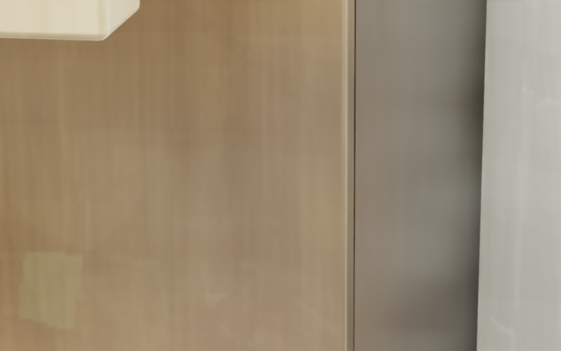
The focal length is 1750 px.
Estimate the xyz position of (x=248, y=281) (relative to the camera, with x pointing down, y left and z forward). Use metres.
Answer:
(0.028, 0.009, 0.471)

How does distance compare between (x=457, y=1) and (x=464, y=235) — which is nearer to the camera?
(x=457, y=1)

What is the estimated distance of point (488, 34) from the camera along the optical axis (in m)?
1.064

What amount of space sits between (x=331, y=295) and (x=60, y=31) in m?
0.248

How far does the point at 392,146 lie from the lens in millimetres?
569

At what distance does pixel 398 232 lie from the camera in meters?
0.598

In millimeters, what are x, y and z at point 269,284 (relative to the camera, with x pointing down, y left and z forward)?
(29, 3, 470)

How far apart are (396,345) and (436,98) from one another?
149mm

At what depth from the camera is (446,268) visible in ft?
2.723

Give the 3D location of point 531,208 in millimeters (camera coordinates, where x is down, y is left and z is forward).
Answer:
(21, -157, 1094)

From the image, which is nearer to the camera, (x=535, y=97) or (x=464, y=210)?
(x=464, y=210)

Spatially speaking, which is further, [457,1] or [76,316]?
[457,1]

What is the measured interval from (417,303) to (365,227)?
18.3cm

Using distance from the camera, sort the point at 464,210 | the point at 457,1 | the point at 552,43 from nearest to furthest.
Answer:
the point at 457,1
the point at 464,210
the point at 552,43

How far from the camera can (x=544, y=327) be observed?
111.7 cm

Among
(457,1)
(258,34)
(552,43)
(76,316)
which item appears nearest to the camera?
(258,34)

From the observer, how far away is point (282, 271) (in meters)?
0.468

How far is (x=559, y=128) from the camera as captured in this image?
42.30 inches

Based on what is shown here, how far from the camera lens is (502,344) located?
1.125m

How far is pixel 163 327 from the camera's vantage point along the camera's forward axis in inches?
18.88

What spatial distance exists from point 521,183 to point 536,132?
0.113ft

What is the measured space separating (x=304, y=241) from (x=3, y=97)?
89mm
